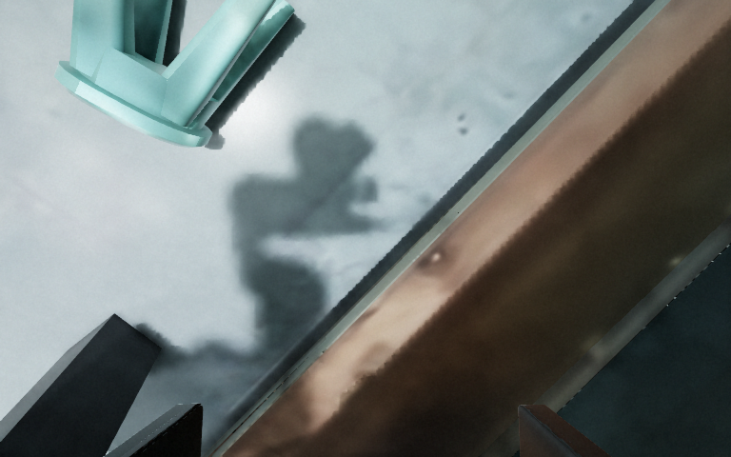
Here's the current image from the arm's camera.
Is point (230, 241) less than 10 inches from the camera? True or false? False.
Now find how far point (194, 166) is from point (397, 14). About 18.2 inches.
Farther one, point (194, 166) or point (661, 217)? Point (661, 217).
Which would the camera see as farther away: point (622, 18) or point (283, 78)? Point (622, 18).
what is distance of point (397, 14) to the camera About 24.0 inches.
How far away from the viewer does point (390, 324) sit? About 25.8 inches.
